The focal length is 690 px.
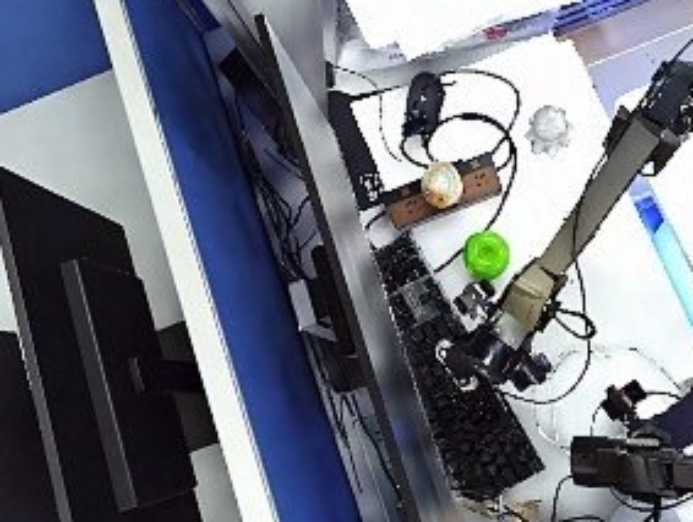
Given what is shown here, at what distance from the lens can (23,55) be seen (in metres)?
1.232

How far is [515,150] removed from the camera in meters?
1.180

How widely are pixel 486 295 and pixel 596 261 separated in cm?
26.6

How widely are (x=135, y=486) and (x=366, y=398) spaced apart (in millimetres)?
423

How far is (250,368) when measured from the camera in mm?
823

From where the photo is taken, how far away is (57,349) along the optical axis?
0.840 metres

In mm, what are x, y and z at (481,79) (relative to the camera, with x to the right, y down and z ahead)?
(242, -325, 1223)

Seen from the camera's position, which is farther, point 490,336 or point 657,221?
point 657,221

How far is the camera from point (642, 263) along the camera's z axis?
112.3 centimetres

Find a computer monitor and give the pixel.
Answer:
[322, 305]

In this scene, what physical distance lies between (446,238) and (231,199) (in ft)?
1.236

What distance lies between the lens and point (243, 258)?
990mm

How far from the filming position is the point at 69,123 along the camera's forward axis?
134.7 centimetres

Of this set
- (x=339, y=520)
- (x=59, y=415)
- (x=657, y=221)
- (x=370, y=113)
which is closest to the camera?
(x=59, y=415)

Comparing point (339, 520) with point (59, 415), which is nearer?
point (59, 415)

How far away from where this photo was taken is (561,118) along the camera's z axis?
3.692 feet

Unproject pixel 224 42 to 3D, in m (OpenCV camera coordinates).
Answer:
(-0.237, -0.423, 1.325)

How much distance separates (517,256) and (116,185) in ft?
2.467

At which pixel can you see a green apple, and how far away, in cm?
(481,246), 110.2 cm
